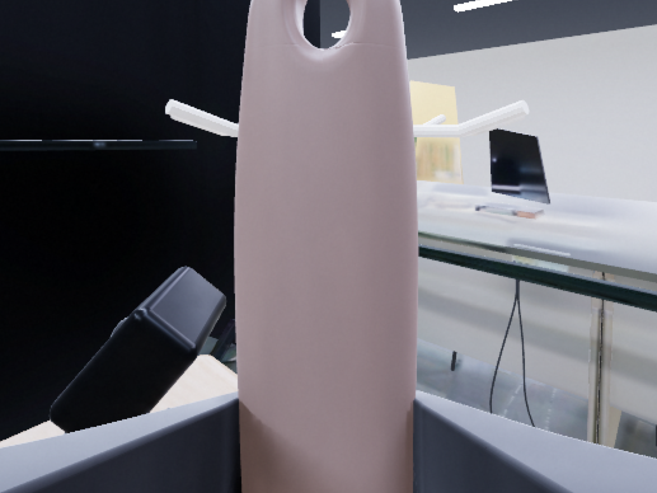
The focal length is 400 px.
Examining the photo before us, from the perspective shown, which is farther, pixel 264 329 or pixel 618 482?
pixel 264 329

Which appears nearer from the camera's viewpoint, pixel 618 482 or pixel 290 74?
pixel 618 482

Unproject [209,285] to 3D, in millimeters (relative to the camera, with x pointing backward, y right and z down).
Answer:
(-159, -44, 10)

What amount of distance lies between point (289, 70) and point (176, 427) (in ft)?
0.123

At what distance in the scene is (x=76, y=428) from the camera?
131mm

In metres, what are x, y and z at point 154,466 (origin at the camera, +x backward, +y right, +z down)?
(-0.035, -0.013, 0.015)

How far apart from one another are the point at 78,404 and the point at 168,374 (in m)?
0.026

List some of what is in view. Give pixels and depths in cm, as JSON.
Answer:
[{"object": "beige ladle", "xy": [319, 464], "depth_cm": 5.2}, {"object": "white hook stand", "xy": [489, 121], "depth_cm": 9.0}]

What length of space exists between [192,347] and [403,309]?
92 millimetres

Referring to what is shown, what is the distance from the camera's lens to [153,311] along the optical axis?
125mm

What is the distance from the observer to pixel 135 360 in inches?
4.95

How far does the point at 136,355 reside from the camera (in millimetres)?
125

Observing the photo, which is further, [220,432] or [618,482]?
[220,432]

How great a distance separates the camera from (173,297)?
0.450ft

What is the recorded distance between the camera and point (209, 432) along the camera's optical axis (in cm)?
4.6

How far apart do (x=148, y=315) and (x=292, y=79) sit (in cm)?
9.8

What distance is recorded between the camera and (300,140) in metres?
0.047

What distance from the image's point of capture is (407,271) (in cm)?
5.0
